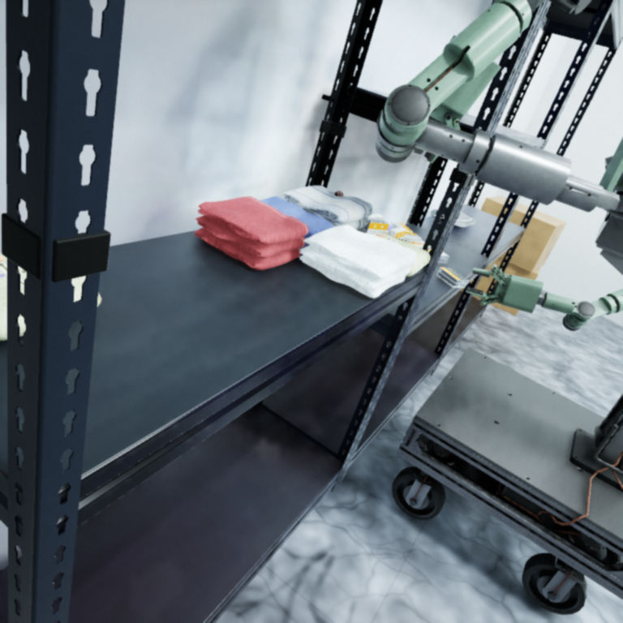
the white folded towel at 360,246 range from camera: 0.931 m
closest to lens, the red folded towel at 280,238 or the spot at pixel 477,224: the red folded towel at 280,238
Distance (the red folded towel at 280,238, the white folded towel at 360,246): 0.170 m
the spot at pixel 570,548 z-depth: 1.121 m
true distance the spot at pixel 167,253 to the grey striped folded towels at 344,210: 0.395 m
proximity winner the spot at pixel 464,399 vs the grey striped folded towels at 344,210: the grey striped folded towels at 344,210
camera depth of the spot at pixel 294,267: 0.912 m
